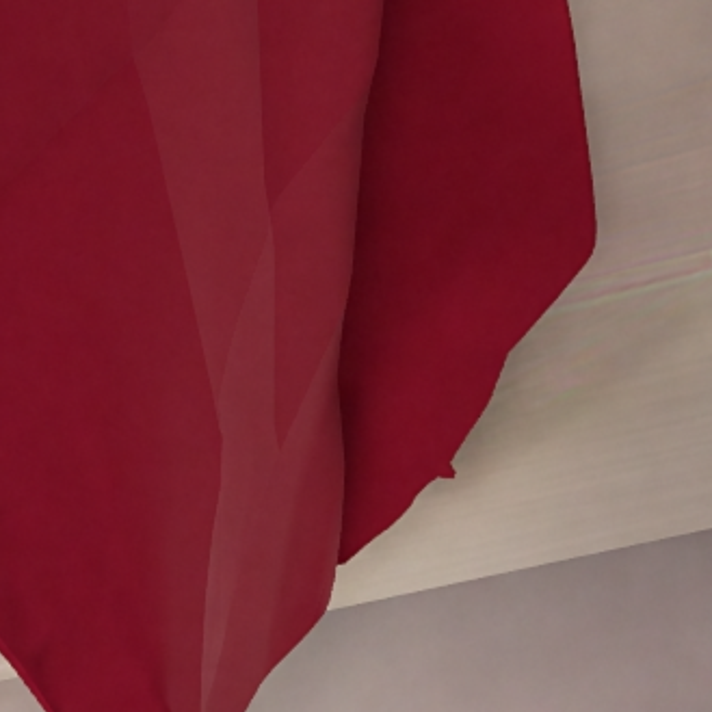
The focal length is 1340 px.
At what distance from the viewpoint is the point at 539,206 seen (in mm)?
240

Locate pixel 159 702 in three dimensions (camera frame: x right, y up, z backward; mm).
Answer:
(-15, -27, -104)

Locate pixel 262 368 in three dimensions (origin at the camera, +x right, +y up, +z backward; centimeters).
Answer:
(-1.3, -0.2, -18.5)

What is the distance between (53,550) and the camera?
0.10 metres

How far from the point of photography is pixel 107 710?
0.338ft

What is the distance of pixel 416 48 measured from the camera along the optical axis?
0.21 m

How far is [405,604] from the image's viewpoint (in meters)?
0.31

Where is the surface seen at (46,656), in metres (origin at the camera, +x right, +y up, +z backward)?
(-0.024, -0.023, -0.101)

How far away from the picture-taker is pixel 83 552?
0.10 metres

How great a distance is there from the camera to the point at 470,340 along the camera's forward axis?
255 millimetres

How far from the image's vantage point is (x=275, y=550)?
0.22m

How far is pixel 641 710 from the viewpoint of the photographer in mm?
276
